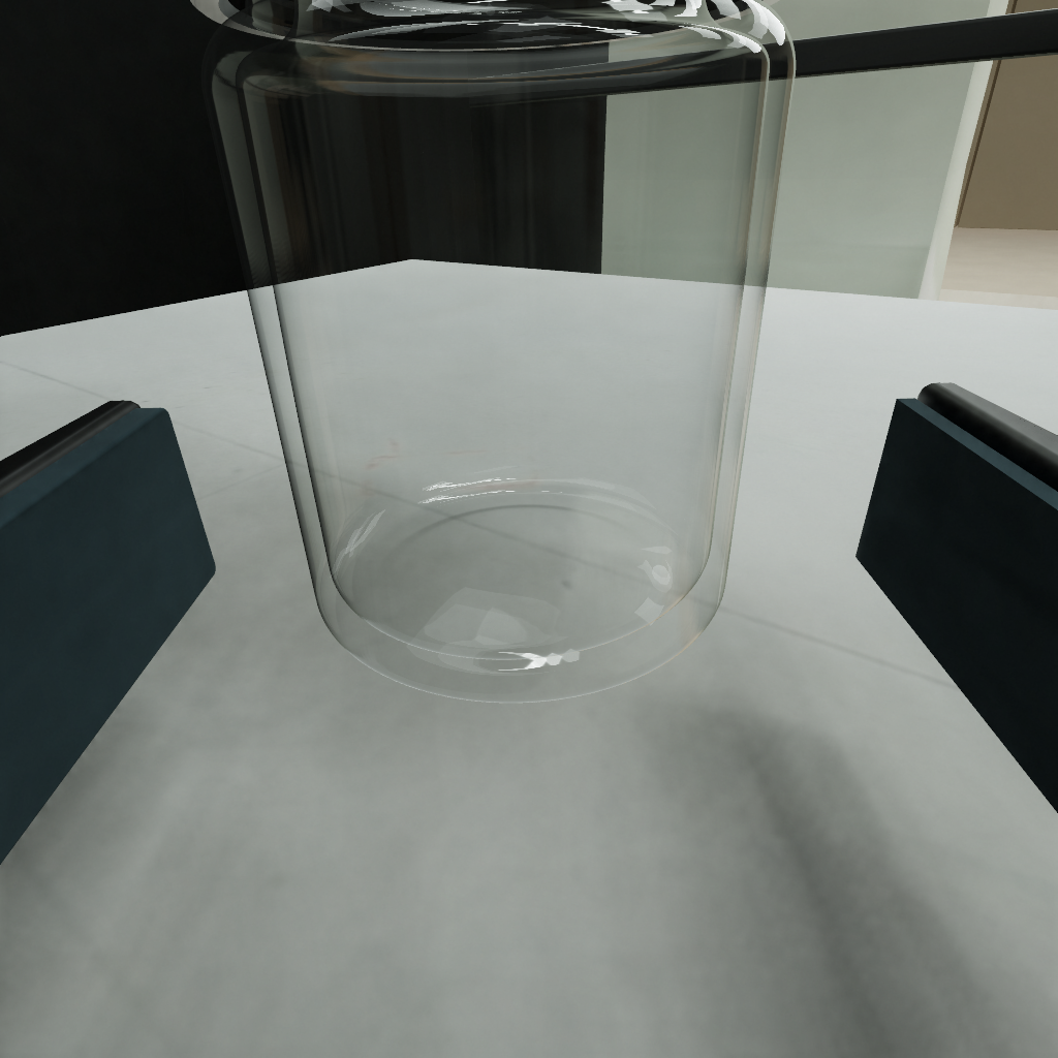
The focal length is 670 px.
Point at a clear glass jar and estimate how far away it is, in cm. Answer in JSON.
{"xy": [491, 461], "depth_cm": 7.6}
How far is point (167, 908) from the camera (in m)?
0.073
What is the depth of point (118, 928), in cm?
7.1
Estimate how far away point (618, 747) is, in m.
0.091
